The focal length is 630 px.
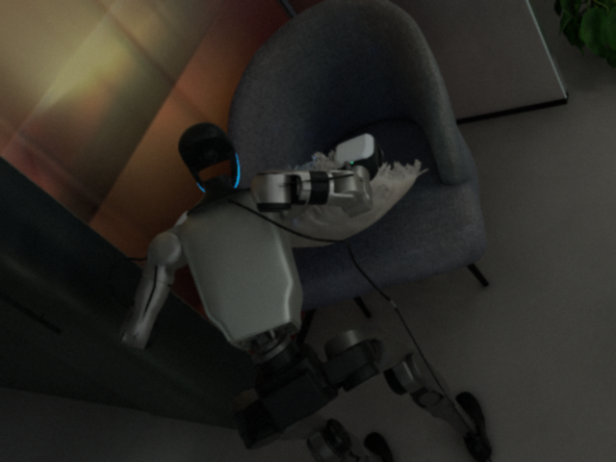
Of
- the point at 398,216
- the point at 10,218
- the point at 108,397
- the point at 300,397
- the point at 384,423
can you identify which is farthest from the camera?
the point at 108,397

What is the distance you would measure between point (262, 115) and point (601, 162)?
3.626 ft

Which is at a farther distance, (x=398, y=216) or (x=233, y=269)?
(x=398, y=216)

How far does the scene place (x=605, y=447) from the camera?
1526 mm

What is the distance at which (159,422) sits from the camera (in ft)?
8.083

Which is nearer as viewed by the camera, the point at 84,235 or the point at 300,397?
the point at 300,397

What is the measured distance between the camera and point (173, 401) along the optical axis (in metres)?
2.176

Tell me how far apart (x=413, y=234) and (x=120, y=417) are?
1.586 meters

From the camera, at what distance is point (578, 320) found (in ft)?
5.775

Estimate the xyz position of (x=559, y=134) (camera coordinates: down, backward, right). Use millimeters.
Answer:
(-340, -2216, 883)

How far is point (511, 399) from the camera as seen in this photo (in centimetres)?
172.8

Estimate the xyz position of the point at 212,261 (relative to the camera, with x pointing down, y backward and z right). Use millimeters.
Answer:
(60, -1246, -189)

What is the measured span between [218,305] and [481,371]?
3.103 feet

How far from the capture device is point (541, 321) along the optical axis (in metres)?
1.820

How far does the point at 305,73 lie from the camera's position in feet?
6.678

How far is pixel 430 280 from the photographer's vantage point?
2.139m

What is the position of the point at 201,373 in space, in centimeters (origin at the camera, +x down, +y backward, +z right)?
(44.5, -196.5, -33.1)

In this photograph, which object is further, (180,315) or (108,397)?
(108,397)

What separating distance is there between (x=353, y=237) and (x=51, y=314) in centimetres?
87.5

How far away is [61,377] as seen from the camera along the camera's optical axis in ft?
8.181

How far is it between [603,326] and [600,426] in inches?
11.05

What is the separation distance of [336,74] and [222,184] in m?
0.856

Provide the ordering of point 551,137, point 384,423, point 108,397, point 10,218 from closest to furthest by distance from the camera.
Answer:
point 10,218, point 384,423, point 551,137, point 108,397
